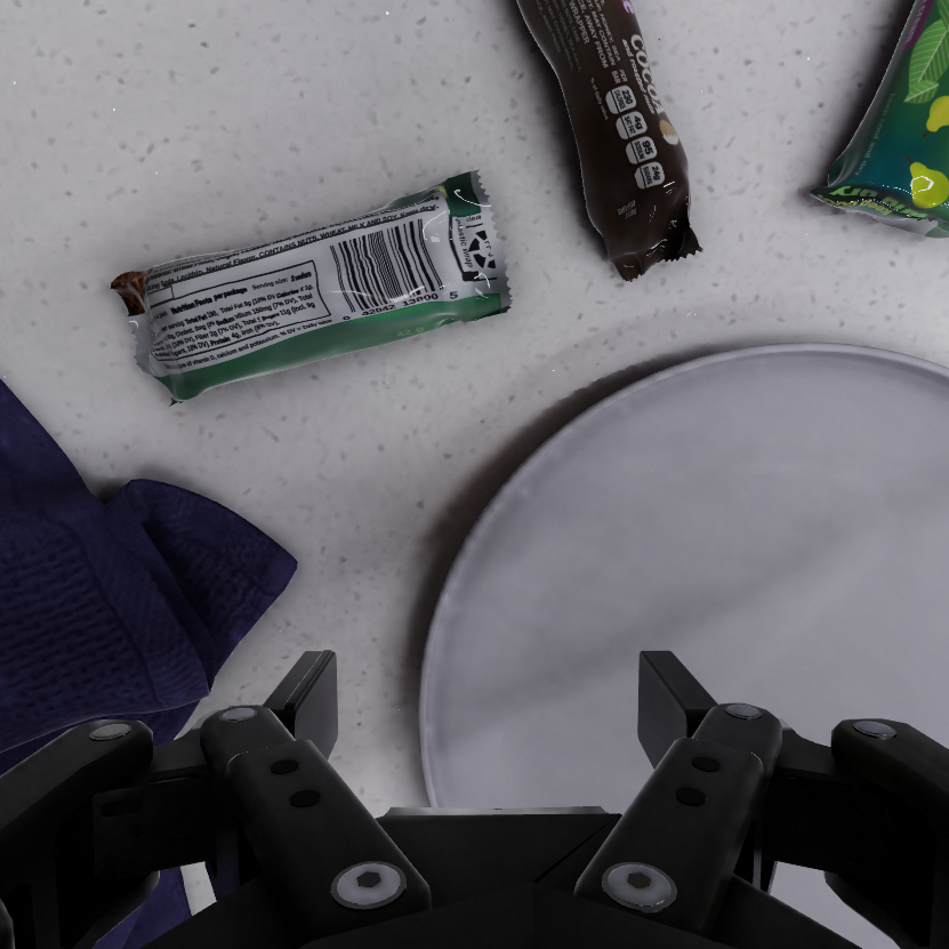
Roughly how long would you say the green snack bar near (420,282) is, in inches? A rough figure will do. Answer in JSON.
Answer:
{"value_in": 5}
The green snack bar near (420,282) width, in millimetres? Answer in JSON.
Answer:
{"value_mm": 41}
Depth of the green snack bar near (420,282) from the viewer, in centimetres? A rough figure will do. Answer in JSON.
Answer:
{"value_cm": 22}
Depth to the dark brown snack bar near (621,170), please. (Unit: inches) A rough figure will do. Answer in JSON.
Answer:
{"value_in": 9}
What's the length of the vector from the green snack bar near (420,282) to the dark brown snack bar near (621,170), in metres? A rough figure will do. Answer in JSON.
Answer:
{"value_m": 0.07}
